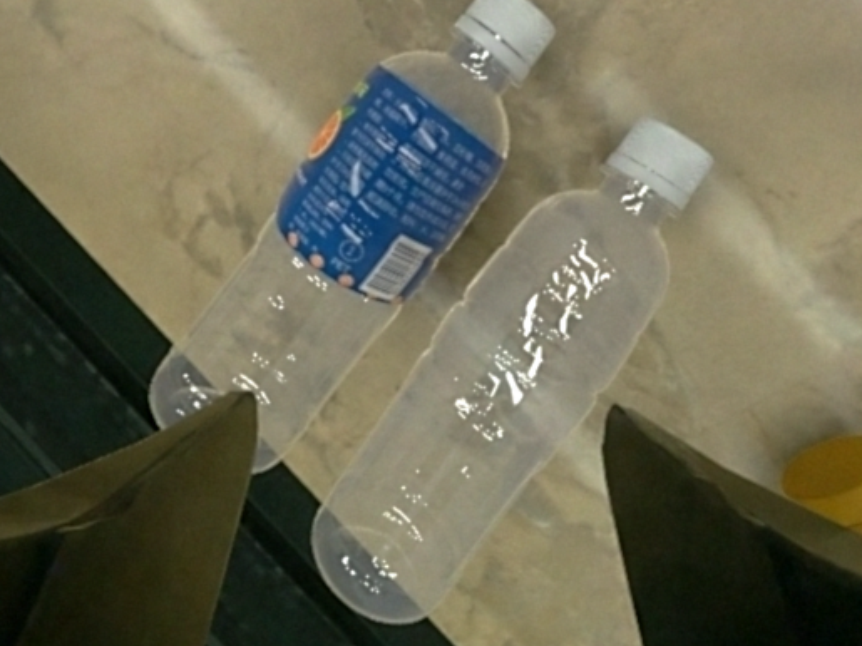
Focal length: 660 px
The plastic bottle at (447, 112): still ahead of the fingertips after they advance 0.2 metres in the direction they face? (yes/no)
no
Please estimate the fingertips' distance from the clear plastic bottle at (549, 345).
about 0.084 metres
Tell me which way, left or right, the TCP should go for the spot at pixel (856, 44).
right
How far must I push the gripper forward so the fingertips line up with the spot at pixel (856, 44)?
about 0.153 metres
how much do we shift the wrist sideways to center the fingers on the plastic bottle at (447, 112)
right by 0.003 metres
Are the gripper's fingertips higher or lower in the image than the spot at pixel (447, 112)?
lower
